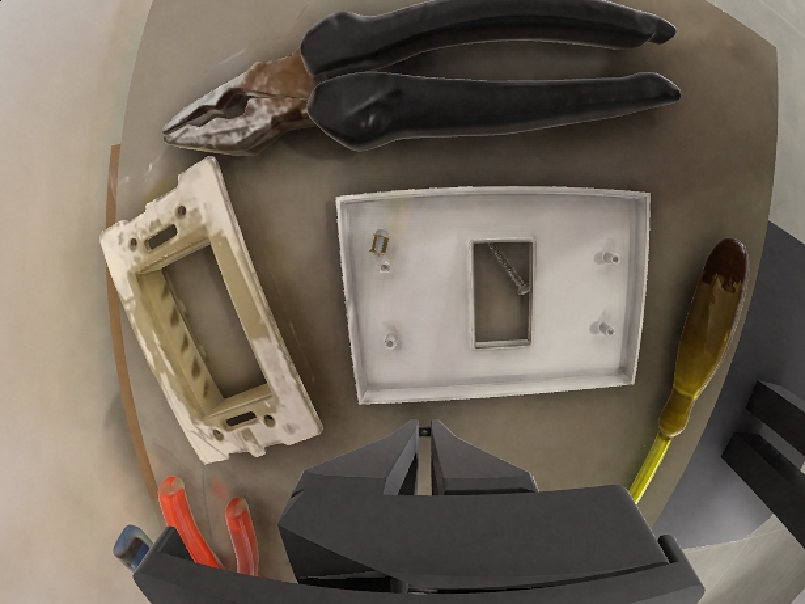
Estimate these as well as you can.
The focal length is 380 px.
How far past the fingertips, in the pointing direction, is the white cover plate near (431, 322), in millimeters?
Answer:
18 millimeters
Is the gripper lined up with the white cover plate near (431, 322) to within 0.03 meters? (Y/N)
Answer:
N
